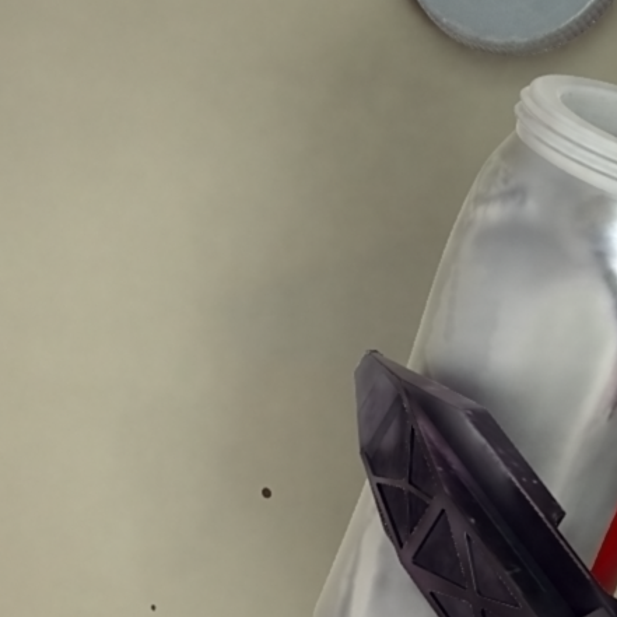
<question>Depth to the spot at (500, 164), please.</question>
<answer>Roughly 431 mm from the viewpoint.</answer>
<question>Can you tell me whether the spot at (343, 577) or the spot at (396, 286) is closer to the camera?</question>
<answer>It looks like the spot at (343, 577) is nearer.</answer>
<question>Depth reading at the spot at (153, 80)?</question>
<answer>About 593 mm.</answer>
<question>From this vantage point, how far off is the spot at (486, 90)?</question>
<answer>570 mm or so.</answer>
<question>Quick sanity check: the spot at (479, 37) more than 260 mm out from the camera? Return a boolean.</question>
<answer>true</answer>
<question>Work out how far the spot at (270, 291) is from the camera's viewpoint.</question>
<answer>The depth is 578 mm.</answer>
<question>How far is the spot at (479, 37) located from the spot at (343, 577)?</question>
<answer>Somewhere around 155 mm.</answer>
